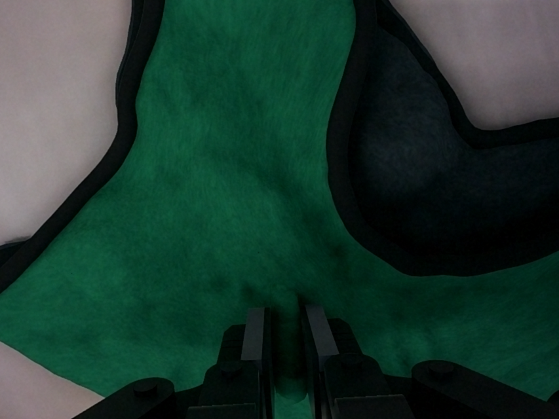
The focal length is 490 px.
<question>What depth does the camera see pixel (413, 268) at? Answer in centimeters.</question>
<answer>Depth: 15.8 centimeters.</answer>
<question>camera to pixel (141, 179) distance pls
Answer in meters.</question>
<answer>That's 0.160 meters.</answer>
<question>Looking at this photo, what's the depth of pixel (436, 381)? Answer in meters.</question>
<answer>It's 0.102 meters away.</answer>
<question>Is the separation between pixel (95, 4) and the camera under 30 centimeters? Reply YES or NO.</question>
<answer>YES</answer>
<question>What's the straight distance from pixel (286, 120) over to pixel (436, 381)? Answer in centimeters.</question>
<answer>About 8.6 centimeters apart.</answer>
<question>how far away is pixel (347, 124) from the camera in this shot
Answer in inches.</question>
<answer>5.8 inches.</answer>
